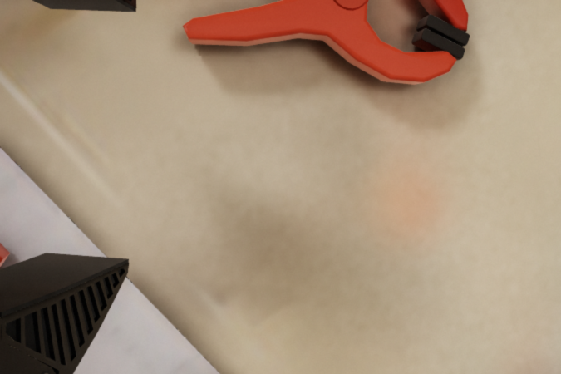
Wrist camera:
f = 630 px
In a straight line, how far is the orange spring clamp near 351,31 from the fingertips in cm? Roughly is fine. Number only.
11
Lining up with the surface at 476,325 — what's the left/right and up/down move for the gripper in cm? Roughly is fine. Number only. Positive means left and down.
(-13, 9)
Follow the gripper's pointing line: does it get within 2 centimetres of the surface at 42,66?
no
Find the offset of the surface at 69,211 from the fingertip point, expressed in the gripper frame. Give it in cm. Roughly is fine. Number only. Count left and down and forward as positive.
(3, 3, 4)
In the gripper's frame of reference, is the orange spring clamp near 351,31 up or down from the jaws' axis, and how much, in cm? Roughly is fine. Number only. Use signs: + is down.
-4
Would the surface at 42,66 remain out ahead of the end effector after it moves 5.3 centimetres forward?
no
